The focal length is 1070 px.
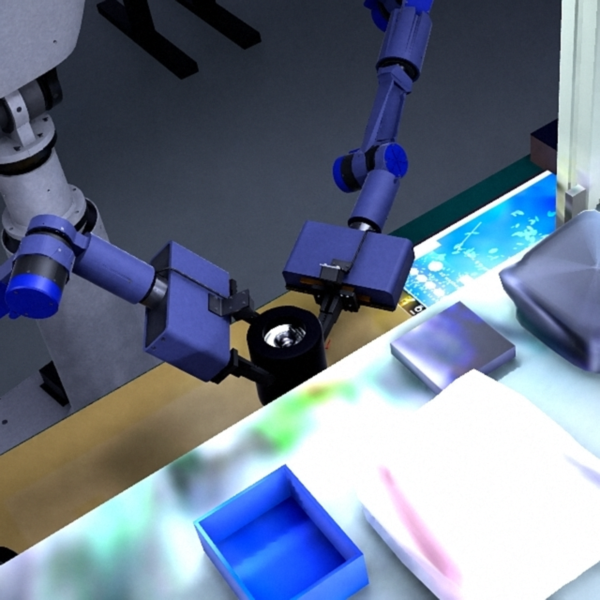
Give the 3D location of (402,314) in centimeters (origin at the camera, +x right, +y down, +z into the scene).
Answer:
(14.9, 2.1, 154.6)

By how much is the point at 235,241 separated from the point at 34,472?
1.537 meters

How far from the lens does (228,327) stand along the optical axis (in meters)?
1.191

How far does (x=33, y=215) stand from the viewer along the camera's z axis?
1646 mm

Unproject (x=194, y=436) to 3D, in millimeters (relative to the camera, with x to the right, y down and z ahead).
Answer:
(-142, 184, 1440)

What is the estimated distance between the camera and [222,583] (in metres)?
0.818

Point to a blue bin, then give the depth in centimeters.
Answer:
[246,537], 84.0 centimeters

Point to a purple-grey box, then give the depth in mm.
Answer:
[442,364], 924 mm

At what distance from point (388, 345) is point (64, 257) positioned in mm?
348

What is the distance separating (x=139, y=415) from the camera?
58.31 inches

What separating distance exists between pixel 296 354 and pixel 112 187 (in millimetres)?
2084

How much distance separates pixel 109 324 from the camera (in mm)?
1800

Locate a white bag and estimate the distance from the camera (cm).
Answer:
[492, 472], 79.5 cm

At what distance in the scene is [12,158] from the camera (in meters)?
1.558

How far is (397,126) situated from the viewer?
1.510 m

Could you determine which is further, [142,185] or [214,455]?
[142,185]

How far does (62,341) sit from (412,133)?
5.342 ft

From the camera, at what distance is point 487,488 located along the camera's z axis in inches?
30.89

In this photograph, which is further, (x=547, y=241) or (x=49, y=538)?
(x=547, y=241)
